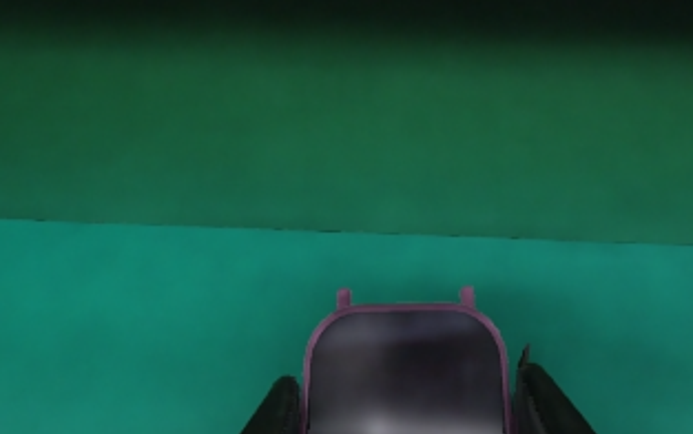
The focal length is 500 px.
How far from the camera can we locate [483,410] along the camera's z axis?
0.089 meters

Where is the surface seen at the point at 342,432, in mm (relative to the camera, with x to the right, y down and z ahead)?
(0, 36, 92)

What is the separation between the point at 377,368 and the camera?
0.093 meters

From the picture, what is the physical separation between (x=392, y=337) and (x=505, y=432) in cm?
2.5

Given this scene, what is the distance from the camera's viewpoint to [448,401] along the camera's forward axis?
90 mm

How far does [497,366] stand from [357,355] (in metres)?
0.025

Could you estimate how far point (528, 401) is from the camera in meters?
0.085

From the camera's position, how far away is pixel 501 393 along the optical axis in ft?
0.294

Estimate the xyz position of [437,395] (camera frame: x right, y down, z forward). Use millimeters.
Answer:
(17, 30, 91)

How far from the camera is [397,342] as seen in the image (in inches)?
3.70

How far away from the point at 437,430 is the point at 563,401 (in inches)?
0.86

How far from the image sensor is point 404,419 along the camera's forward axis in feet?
0.298

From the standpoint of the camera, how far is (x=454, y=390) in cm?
9.1
